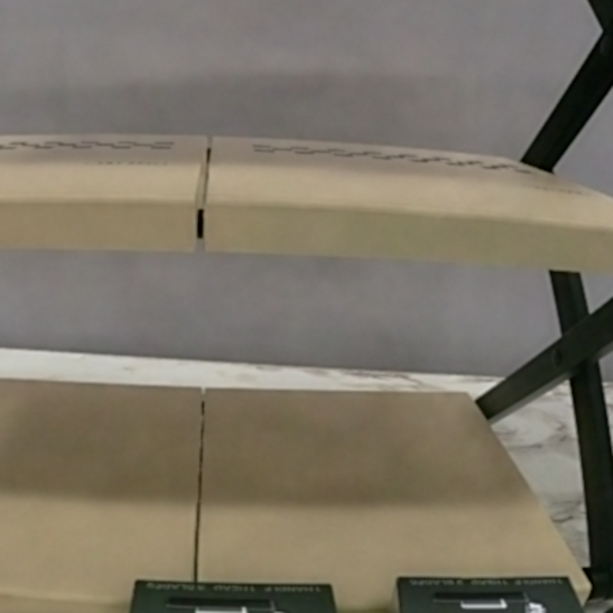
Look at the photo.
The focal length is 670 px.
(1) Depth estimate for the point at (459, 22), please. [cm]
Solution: Approx. 56.2 centimeters
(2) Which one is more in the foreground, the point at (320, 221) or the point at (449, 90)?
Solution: The point at (320, 221)
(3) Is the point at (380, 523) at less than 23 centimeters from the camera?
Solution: Nope
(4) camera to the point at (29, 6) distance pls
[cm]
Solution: Approx. 52.8 centimeters
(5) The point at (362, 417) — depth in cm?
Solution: Approx. 52.3 centimeters
